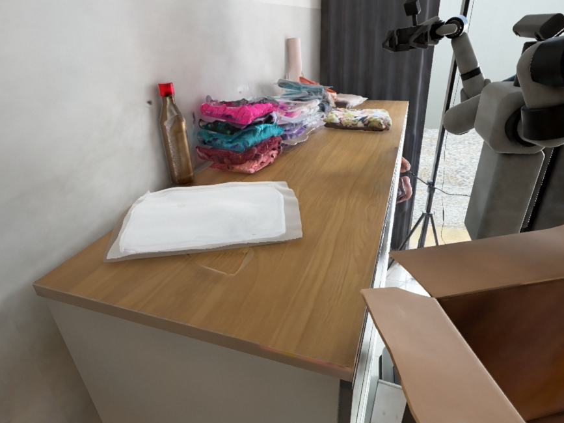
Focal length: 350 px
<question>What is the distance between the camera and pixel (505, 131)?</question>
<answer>77.2 centimetres</answer>
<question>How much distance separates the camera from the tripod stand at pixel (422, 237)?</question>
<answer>209.6 centimetres</answer>
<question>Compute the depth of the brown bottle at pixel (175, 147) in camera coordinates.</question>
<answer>79.7 centimetres</answer>
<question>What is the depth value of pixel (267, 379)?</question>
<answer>43.8 centimetres</answer>
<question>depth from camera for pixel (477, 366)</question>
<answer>32.6 centimetres</answer>
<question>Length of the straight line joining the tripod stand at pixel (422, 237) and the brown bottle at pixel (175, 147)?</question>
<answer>171.3 centimetres</answer>
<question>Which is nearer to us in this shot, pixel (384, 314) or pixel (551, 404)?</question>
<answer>pixel (384, 314)</answer>
